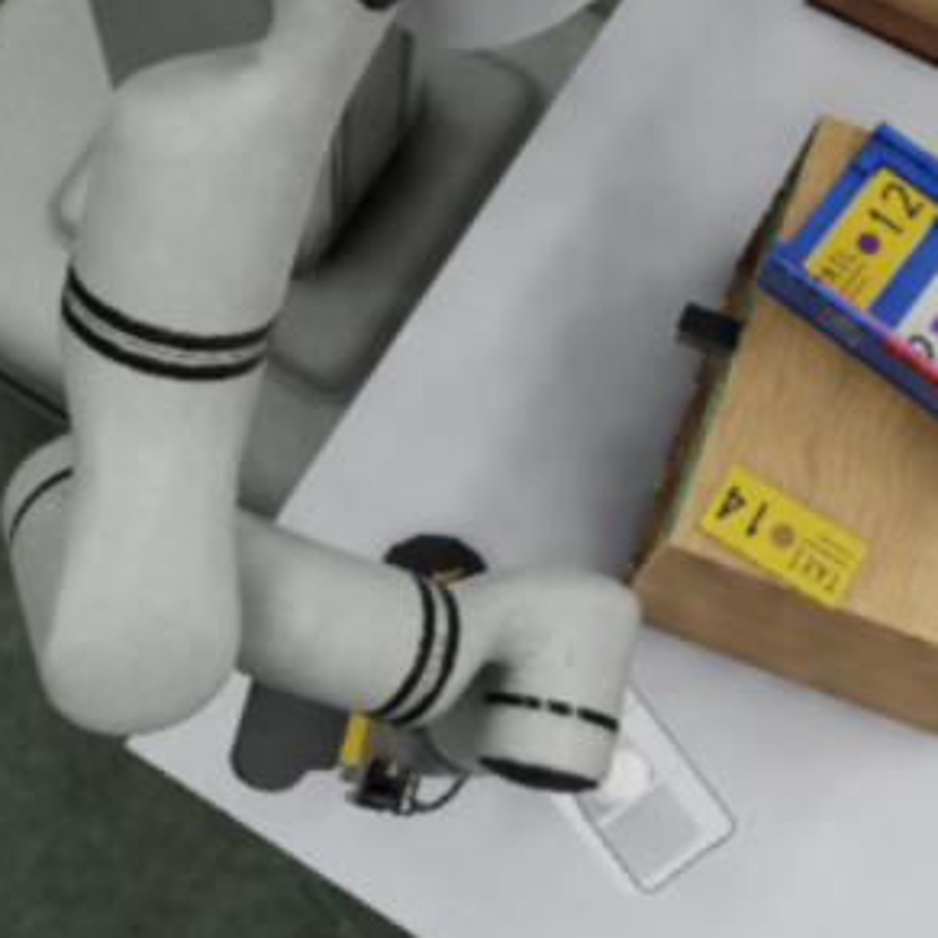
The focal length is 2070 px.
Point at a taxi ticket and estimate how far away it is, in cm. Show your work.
Location: (730, 520)
Edge pixels: (715, 496), (850, 579)
Apparent size = sqrt((850 - 715)^2 + (579 - 496)^2) = 158 px
Real size: about 7.6 cm
Distance from the camera = focal length * real size / apparent size = 2070 * 7.6 / 158 = 99.6 cm
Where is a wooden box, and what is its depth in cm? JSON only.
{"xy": [933, 594], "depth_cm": 100.2}
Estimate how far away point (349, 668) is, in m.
0.763
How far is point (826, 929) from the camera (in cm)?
117.9
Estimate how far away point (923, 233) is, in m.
1.041
